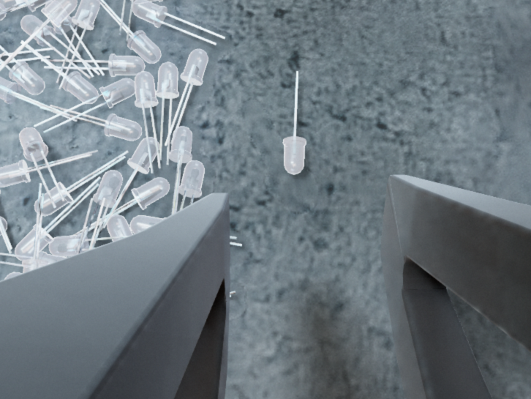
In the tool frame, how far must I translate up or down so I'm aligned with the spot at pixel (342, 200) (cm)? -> down: 2.5 centimeters
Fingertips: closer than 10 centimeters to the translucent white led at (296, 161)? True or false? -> true
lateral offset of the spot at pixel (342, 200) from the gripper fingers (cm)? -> right: 1.3 centimeters
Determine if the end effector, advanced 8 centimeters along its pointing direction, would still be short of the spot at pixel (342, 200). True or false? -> false
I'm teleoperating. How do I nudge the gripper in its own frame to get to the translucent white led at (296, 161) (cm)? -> right: 0.2 centimeters, then down: 1.5 centimeters, then forward: 5.2 centimeters
